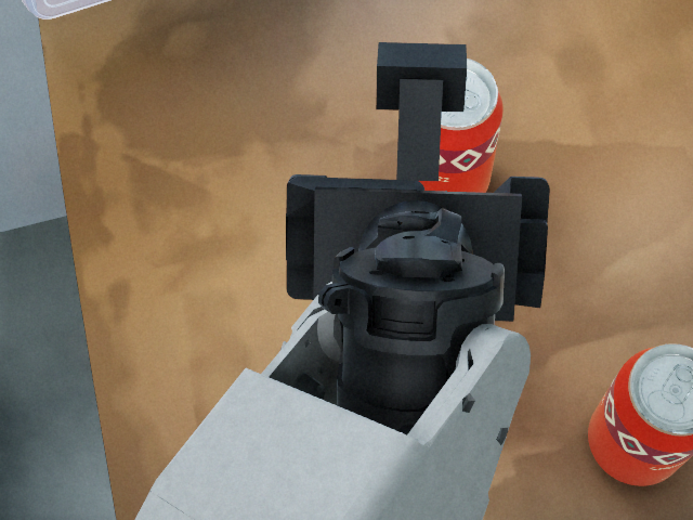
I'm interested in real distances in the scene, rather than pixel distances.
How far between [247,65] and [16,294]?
86.1cm

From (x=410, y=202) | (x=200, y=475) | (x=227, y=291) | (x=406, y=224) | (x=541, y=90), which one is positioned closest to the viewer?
(x=200, y=475)

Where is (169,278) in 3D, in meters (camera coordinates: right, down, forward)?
(-0.129, 0.014, 0.806)

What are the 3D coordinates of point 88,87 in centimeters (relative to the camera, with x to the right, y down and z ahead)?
(-20.5, -13.7, 87.5)

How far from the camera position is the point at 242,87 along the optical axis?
0.870 meters

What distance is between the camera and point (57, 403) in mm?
1542

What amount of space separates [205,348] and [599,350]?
0.911 feet

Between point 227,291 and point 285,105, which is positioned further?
point 285,105

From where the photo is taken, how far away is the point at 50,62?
2.904 feet

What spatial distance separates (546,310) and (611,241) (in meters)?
0.074

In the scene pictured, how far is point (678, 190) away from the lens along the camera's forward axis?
822 millimetres

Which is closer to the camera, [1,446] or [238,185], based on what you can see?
[238,185]

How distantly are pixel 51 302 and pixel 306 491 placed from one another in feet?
4.253

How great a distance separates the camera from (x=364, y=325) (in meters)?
0.408

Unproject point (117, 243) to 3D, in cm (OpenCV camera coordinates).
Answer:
(-17.0, -1.2, 81.9)

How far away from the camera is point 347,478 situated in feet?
1.222

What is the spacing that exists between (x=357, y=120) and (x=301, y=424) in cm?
48.7

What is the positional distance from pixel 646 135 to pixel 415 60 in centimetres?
37.8

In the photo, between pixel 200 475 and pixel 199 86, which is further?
pixel 199 86

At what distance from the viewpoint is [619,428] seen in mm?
657

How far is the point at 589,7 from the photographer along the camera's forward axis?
890mm

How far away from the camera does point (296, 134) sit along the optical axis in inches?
33.51

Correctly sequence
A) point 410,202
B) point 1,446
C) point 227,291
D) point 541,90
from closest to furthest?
point 410,202 < point 227,291 < point 541,90 < point 1,446
